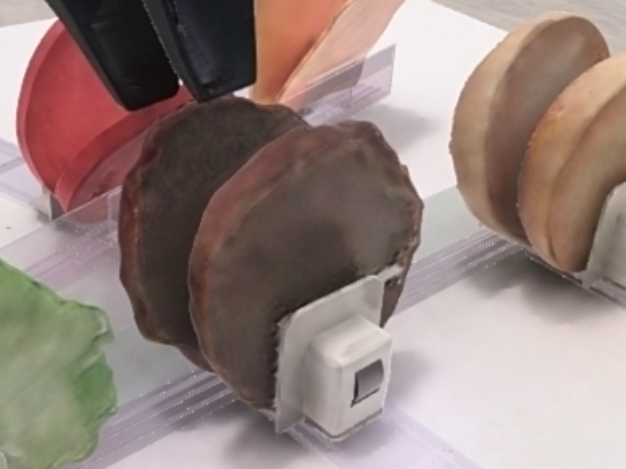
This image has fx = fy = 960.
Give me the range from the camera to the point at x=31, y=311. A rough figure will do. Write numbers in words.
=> Twenty-two centimetres.
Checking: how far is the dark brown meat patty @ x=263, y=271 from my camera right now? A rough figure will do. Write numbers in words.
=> Twenty-seven centimetres.
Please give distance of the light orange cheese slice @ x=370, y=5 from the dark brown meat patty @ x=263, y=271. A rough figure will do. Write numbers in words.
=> Twenty-two centimetres.
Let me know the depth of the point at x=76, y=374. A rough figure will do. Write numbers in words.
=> Twenty-four centimetres.
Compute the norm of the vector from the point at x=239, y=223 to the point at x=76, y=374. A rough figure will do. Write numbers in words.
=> Six centimetres.
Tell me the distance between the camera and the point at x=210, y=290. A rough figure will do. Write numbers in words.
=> Twenty-six centimetres.
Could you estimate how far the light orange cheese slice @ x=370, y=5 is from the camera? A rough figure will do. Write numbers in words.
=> Forty-five centimetres.
